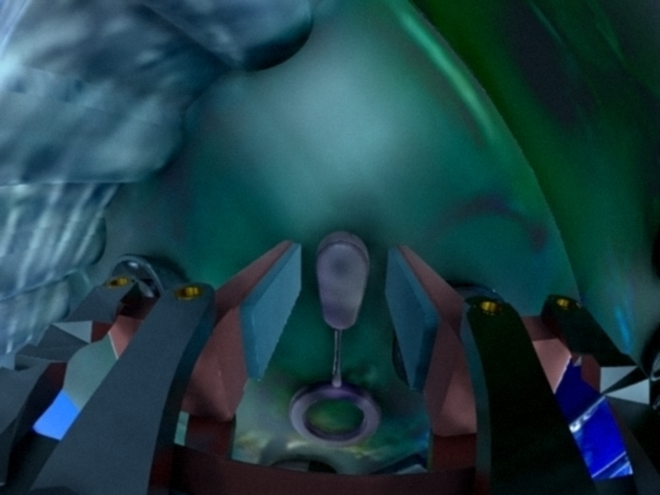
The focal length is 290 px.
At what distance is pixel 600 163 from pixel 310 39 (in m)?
0.166

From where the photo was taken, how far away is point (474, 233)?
12.0 centimetres

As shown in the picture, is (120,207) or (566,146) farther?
(120,207)

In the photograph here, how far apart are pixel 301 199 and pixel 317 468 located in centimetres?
16.7

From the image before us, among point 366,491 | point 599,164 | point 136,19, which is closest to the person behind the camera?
point 366,491

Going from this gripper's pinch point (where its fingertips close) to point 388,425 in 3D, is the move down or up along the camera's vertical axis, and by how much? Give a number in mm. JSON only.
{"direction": "down", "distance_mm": 100}

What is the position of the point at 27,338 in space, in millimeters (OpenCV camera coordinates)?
(-209, 63, 111)

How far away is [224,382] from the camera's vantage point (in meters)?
0.047

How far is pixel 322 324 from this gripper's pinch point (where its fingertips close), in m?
0.037

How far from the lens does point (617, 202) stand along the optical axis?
0.108 meters

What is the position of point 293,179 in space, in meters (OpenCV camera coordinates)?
(-0.016, -0.029, 0.120)

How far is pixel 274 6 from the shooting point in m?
0.075

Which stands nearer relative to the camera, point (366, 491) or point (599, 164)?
point (366, 491)

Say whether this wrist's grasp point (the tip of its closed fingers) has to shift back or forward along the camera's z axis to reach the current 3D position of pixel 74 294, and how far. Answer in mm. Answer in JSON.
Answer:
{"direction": "forward", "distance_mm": 33}

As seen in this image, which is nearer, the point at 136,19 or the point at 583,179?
the point at 136,19

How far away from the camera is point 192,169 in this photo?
0.397 feet

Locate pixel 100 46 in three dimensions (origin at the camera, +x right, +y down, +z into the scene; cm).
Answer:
(-7.4, -6.4, 5.5)

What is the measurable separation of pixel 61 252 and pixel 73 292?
0.225ft

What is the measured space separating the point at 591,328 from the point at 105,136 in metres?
0.143

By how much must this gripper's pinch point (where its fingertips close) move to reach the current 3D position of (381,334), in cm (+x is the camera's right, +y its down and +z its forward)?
(2.0, 3.4, 2.1)

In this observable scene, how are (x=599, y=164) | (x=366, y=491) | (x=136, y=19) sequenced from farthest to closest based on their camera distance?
(x=599, y=164) > (x=136, y=19) > (x=366, y=491)

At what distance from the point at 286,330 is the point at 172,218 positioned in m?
0.080

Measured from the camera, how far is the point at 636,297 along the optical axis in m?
0.120

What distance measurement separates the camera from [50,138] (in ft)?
0.180

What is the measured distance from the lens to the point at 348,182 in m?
0.119

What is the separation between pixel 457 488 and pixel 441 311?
0.039 meters

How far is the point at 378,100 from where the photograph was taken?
109 mm
